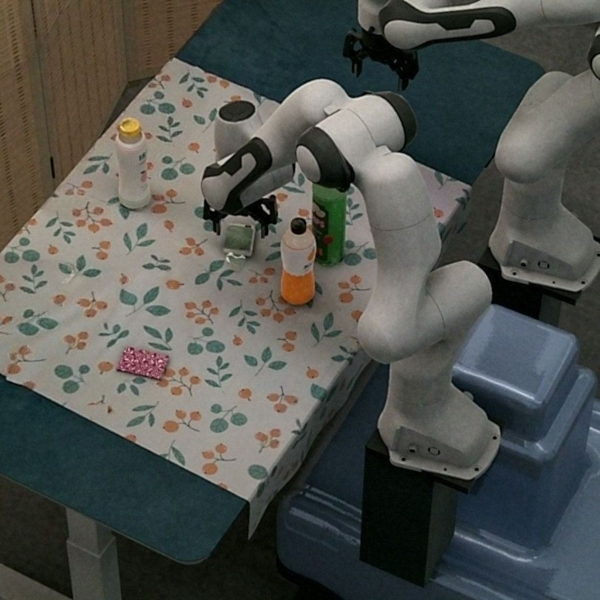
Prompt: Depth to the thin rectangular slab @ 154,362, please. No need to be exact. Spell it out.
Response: Four hundred twenty-one centimetres

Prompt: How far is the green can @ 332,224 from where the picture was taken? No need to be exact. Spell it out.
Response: Four hundred twenty-eight centimetres

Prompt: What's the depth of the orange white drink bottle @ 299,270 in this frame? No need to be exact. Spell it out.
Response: Four hundred twenty-three centimetres

